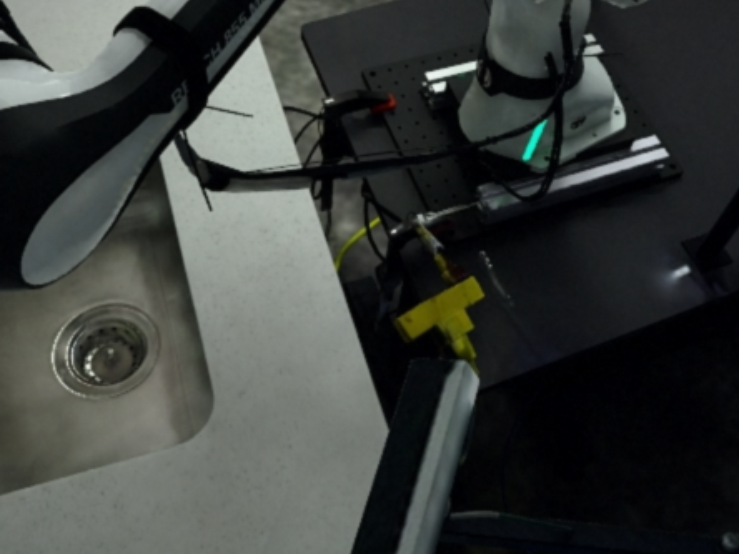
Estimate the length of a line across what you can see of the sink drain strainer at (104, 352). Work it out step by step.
Actual size: about 8.1 cm
Edges: (69, 352), (142, 352)
Size in pixels = 142 - 69 = 73 px
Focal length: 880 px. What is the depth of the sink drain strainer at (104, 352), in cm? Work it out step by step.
Depth = focal length * actual size / size in pixels = 880 * 8.1 / 73 = 97.6 cm
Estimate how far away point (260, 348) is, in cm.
88.3
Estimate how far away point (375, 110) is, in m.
1.222
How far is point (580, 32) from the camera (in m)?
1.003
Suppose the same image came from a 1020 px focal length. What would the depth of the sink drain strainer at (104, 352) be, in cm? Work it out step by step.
Depth = focal length * actual size / size in pixels = 1020 * 8.1 / 73 = 113.2 cm
